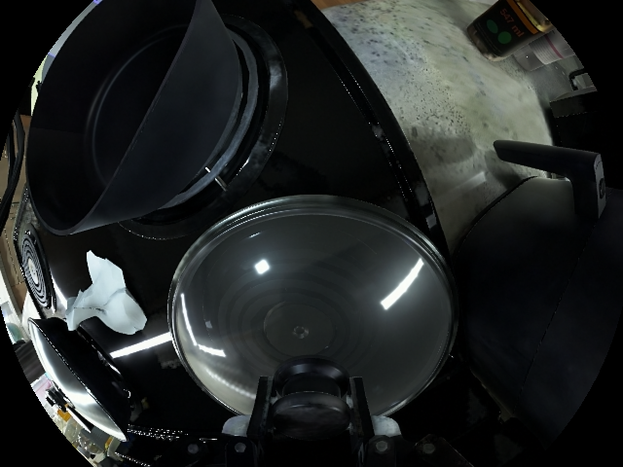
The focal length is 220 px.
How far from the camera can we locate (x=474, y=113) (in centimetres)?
19.6

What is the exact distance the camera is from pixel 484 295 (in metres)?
0.154

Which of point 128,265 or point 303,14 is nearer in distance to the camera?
point 303,14

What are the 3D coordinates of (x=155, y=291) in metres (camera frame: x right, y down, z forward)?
(-0.158, 0.059, 0.178)

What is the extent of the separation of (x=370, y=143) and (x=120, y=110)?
235 mm

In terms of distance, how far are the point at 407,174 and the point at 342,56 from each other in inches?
4.30

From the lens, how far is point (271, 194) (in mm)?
164

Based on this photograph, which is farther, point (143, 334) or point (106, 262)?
point (143, 334)

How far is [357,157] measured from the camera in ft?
0.522

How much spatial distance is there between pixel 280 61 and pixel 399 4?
228 millimetres

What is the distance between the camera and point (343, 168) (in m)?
0.161

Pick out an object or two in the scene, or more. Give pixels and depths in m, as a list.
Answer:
- black frying pan (104,370): 0.176 m
- white tissue (121,314): 0.164 m
- saucepan (160,80): 0.127 m

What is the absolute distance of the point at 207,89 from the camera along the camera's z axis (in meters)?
0.088

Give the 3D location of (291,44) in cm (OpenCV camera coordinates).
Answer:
(-1.7, -16.2, 13.9)

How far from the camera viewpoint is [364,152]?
0.158 m

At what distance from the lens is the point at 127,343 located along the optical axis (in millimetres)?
193

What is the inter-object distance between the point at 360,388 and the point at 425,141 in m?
0.235

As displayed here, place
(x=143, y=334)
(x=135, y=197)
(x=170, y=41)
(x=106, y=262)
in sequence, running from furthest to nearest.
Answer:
(x=143, y=334)
(x=106, y=262)
(x=170, y=41)
(x=135, y=197)
